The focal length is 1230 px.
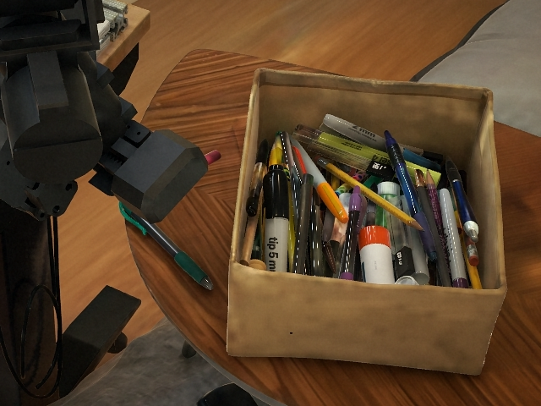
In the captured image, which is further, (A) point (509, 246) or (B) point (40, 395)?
(B) point (40, 395)

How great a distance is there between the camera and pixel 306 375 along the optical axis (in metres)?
0.957

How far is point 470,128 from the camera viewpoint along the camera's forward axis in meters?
1.076

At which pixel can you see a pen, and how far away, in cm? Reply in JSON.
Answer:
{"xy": [353, 216], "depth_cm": 100.9}

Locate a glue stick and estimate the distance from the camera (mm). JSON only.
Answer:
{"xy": [368, 244], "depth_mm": 988}

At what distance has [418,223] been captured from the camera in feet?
3.281

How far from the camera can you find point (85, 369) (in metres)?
1.930

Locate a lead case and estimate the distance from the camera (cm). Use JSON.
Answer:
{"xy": [339, 154], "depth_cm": 106.3}

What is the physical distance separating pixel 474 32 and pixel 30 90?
3.630ft

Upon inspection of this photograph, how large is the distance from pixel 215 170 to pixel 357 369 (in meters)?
0.246

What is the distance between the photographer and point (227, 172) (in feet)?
3.641

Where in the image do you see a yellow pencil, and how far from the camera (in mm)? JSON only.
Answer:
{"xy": [368, 192], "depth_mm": 1030}

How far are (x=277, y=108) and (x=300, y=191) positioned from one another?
9.2cm

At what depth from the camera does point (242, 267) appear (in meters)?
0.887

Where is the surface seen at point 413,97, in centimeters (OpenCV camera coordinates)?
(12.4, -9.1, 106.3)

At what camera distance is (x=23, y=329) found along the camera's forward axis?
161.7cm

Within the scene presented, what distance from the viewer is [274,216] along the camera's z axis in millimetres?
986

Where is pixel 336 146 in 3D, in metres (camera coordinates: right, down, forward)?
(0.057, -0.049, 1.072)

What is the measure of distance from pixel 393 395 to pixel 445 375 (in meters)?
0.048

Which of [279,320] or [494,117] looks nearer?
[279,320]
